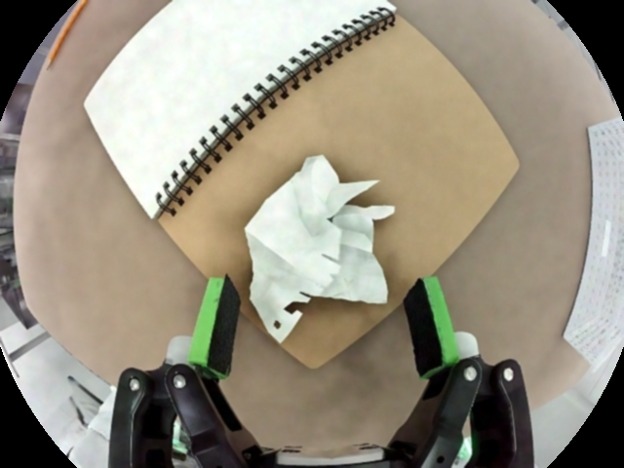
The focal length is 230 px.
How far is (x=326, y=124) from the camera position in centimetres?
11.1

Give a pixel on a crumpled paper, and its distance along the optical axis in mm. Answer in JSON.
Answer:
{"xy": [283, 244], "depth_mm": 85}

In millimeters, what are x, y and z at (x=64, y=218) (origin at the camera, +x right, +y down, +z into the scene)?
(-226, -14, 120)

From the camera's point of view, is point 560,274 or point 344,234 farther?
point 560,274

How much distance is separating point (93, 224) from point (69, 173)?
6.3 cm

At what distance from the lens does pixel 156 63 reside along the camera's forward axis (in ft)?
0.318

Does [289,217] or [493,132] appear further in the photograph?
[493,132]

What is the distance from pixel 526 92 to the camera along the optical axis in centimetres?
10.4

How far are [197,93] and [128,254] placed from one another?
11.7cm

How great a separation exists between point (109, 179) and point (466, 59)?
0.272 m

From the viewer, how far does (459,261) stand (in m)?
0.125

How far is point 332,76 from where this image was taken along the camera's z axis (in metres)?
0.106

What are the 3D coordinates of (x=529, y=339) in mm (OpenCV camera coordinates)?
(224, 109, 139)

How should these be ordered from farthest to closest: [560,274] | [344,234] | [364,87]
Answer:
[560,274] → [364,87] → [344,234]

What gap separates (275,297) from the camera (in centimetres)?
9.5

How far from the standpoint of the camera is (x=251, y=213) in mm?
118

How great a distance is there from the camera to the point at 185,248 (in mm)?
121

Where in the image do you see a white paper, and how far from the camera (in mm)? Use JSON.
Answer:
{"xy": [140, 92], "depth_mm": 100}

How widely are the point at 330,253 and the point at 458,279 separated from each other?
4.12 inches
